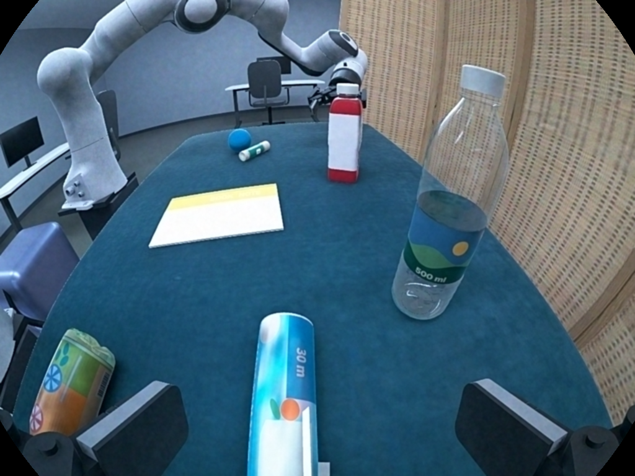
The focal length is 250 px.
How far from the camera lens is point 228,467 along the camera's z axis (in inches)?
5.05

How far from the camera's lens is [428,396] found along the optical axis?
17.6cm

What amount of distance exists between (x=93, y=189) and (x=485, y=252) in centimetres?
80.5

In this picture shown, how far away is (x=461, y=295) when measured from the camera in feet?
0.864

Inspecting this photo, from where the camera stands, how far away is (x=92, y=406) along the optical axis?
0.389ft

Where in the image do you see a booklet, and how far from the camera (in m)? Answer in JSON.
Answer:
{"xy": [259, 209], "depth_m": 0.400}

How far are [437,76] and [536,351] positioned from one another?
3.573 ft

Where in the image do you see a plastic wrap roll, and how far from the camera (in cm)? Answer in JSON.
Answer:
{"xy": [286, 388], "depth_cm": 14.7}

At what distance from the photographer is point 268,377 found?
0.505 ft

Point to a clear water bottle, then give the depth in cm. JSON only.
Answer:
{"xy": [428, 263], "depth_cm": 19.2}

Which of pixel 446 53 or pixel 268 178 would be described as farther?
pixel 446 53

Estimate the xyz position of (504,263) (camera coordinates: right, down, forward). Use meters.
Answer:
(0.278, 0.037, 0.303)

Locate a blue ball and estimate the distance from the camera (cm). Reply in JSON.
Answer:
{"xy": [241, 137], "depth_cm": 60.1}

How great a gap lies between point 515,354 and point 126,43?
84.7 cm

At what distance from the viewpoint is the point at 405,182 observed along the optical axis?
49.5 cm

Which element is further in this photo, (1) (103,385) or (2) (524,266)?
(2) (524,266)

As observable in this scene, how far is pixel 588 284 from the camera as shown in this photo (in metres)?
0.299

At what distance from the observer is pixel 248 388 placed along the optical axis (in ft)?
0.610

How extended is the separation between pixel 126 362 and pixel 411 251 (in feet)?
0.996

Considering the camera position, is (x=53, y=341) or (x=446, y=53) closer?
(x=53, y=341)

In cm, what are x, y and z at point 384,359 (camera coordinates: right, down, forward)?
(6.1, 11.2, 20.8)
